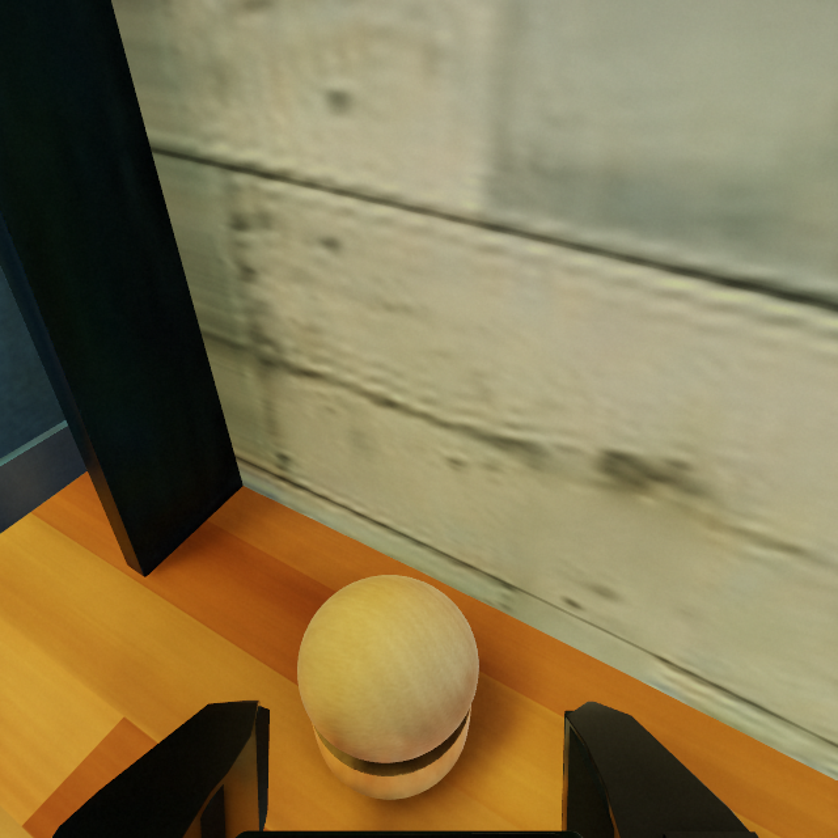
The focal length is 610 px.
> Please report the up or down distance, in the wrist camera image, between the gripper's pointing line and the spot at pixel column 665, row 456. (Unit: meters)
0.050 m up
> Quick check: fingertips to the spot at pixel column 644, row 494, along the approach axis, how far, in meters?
0.024 m
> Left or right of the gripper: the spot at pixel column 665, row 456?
right
